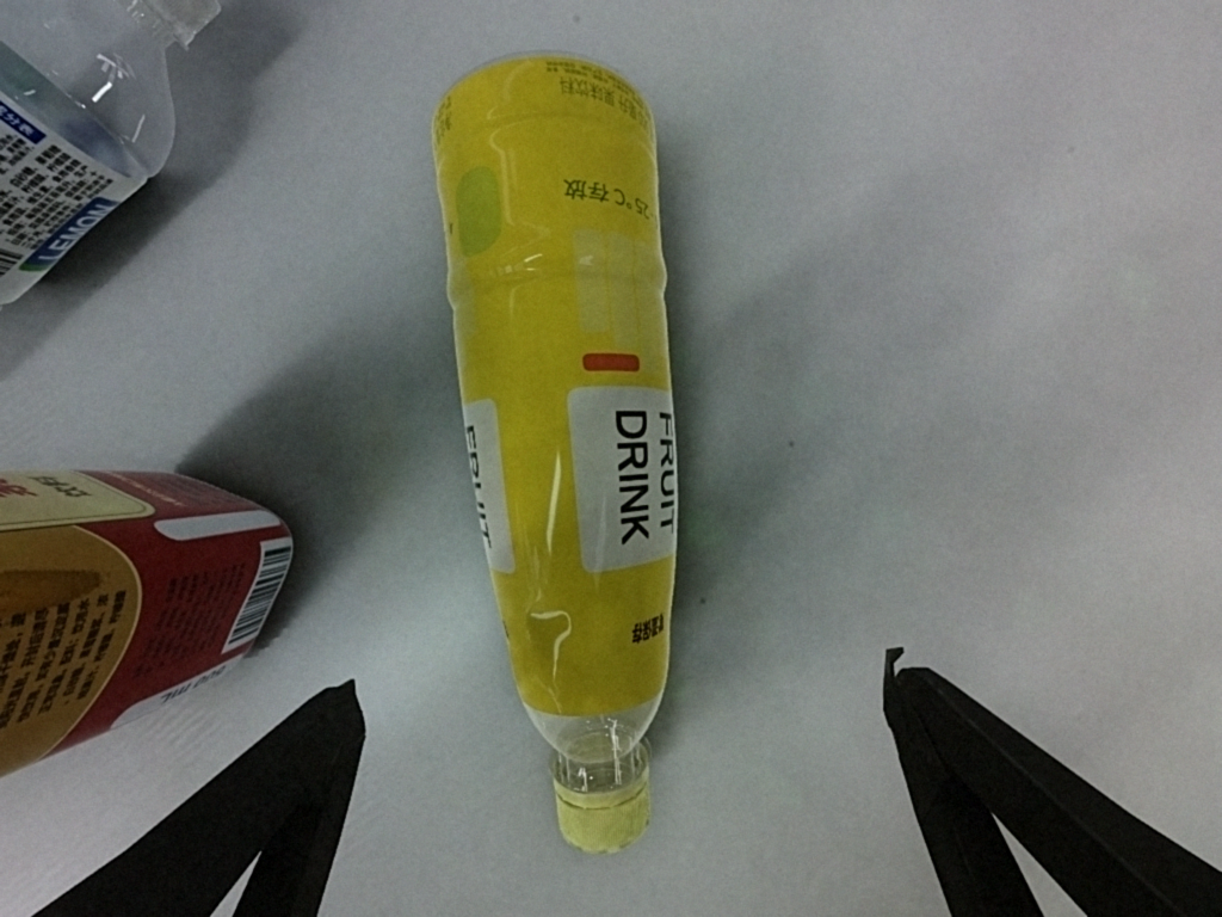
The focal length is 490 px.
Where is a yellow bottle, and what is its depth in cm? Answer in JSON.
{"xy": [553, 388], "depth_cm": 12.2}
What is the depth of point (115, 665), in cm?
12.5
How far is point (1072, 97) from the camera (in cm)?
18.7
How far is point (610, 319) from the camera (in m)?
0.124
